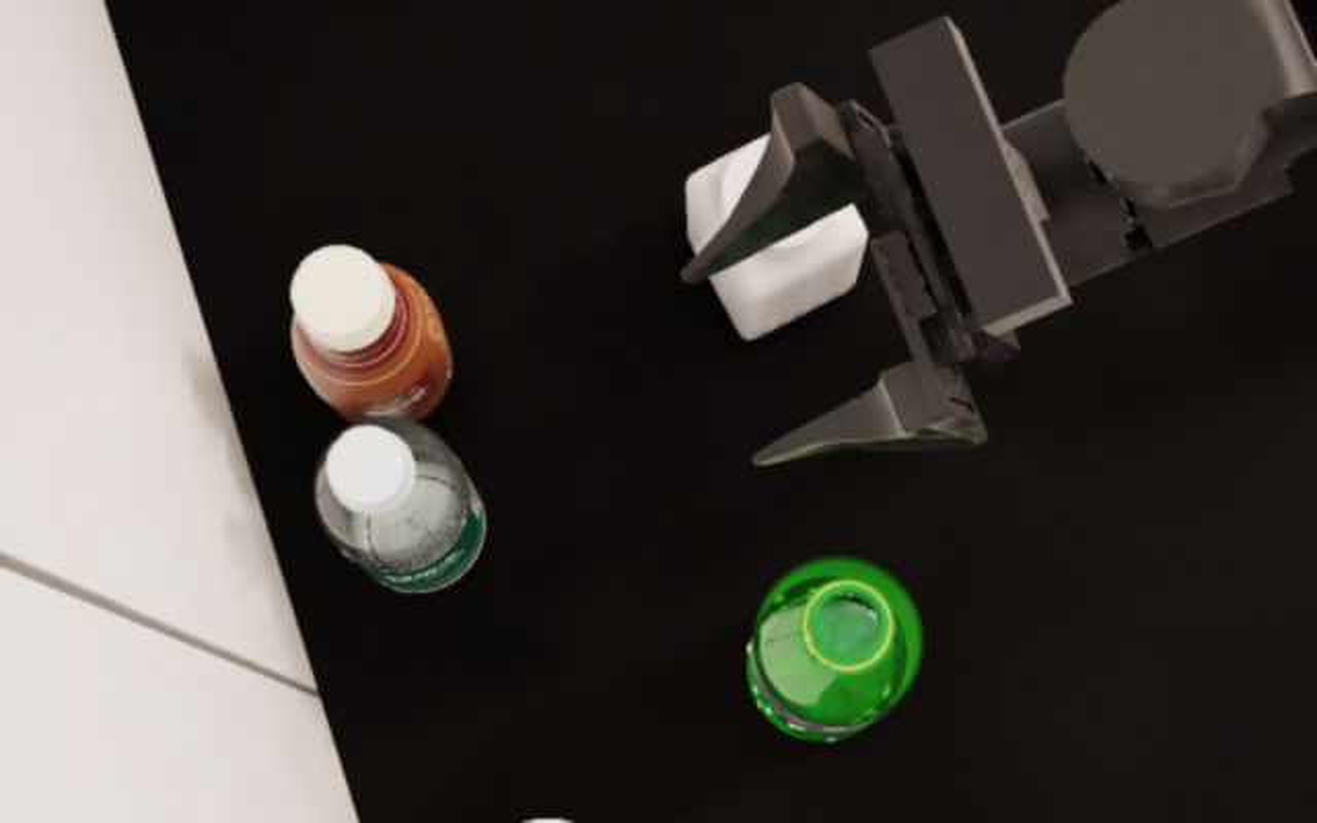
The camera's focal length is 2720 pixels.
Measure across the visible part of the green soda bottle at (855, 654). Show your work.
Real size ≈ 6.1 cm
Edge pixels: (753, 628), (917, 671)
Apparent size = √((917 − 753)² + (671 − 628)²) = 170 px
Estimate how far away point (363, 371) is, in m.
1.061
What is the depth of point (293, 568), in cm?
116.3
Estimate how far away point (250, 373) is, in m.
1.177
